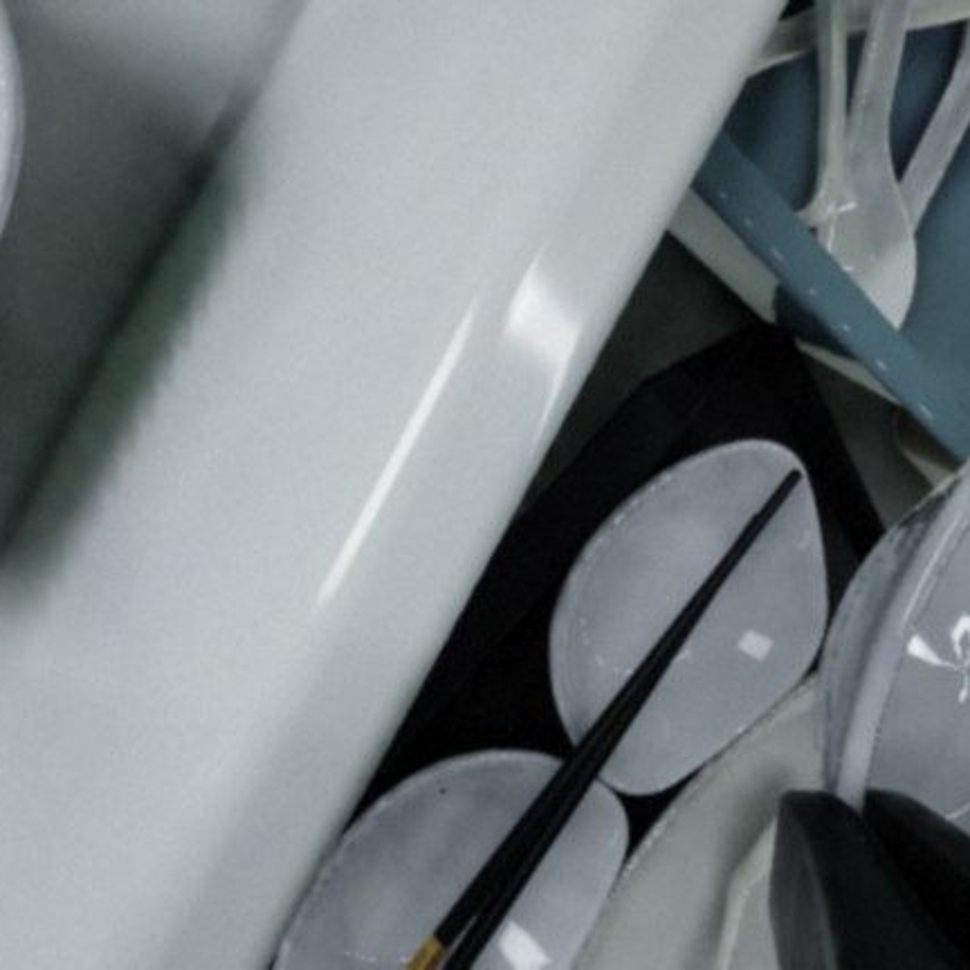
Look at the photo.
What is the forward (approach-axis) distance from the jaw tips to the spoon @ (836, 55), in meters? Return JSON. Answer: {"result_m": 0.181}
